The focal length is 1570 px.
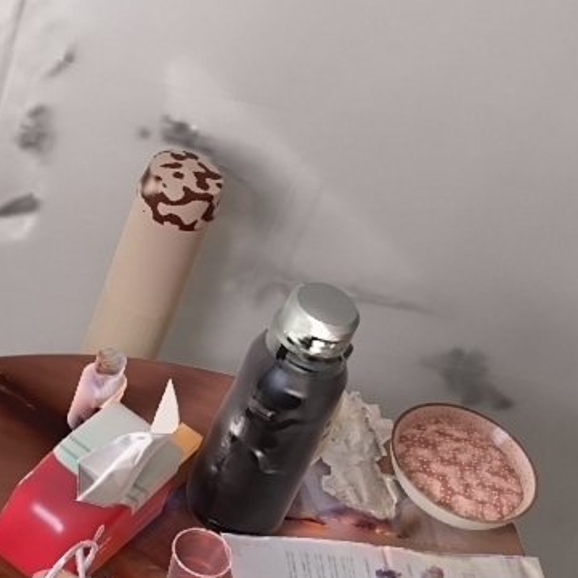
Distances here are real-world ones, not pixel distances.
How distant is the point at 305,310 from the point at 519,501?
0.449 meters

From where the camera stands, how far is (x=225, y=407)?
1.596m

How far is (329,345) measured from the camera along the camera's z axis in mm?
1506

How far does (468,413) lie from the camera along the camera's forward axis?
6.128ft

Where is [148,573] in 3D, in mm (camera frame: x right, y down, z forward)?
(-142, 289, 1591)

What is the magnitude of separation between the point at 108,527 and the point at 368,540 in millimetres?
343

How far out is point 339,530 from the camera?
1726 mm

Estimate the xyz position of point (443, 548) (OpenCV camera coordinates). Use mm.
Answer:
(174, 292, 1760)

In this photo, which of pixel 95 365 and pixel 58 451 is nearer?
pixel 58 451

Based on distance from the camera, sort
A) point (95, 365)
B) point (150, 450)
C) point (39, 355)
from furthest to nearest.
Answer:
point (39, 355), point (95, 365), point (150, 450)

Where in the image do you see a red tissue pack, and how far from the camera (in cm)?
(77,485), 149.6 cm

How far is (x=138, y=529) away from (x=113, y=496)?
0.377 feet

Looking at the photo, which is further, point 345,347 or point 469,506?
point 469,506

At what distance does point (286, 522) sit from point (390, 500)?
0.440ft

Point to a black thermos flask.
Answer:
(259, 423)

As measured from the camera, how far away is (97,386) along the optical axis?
166.1cm

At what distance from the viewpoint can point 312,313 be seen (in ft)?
4.918

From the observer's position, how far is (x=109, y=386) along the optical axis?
166.3cm

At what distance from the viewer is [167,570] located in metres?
1.602

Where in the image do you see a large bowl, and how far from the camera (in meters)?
[440,458], 1.796 meters
